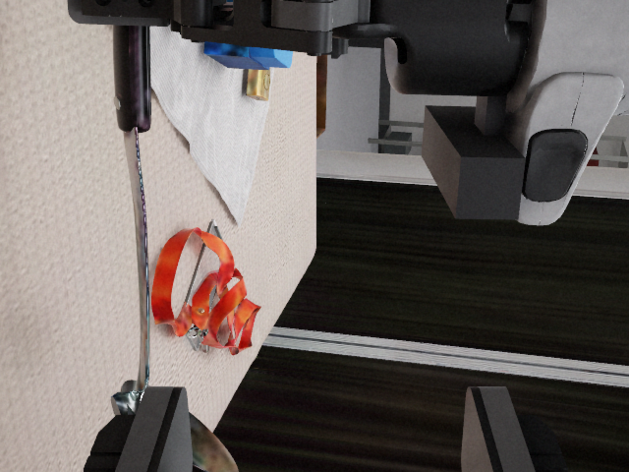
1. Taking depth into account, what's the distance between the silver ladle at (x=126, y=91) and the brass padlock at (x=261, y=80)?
~0.455 meters
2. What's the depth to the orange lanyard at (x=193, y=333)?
~0.727 meters
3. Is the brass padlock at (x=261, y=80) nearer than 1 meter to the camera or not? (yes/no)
yes
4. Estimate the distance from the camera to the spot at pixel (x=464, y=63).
~0.322 meters
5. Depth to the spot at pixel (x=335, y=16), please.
~0.292 meters
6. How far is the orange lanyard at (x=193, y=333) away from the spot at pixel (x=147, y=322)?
~0.349 meters
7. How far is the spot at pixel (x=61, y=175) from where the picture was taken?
~0.494 meters
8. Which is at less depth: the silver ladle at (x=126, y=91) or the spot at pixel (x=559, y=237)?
the silver ladle at (x=126, y=91)
